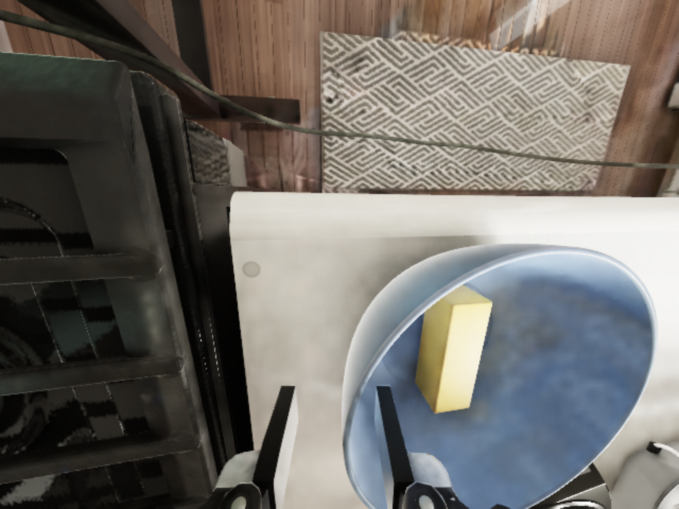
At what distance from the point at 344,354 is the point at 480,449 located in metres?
0.119

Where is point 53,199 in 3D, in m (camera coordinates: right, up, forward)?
(-0.140, 0.027, 0.113)

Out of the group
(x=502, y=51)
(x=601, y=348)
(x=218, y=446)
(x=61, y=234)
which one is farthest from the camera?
(x=502, y=51)

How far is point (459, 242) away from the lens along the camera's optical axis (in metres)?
0.159

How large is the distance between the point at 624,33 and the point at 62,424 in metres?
2.089

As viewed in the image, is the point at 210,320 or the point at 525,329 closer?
the point at 210,320

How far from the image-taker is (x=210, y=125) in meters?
0.875

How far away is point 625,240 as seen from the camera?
0.185m

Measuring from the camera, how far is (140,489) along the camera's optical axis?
0.180 meters

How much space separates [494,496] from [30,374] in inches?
10.14

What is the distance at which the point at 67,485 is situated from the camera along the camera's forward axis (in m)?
0.190

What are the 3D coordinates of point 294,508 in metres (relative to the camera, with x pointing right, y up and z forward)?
(-0.040, -0.223, 0.203)

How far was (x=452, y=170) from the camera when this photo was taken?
108.3 cm

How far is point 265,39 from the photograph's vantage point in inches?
32.84

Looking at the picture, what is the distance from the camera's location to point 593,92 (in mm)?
1101

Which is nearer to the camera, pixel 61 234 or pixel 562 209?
pixel 61 234

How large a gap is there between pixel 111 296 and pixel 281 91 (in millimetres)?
1021
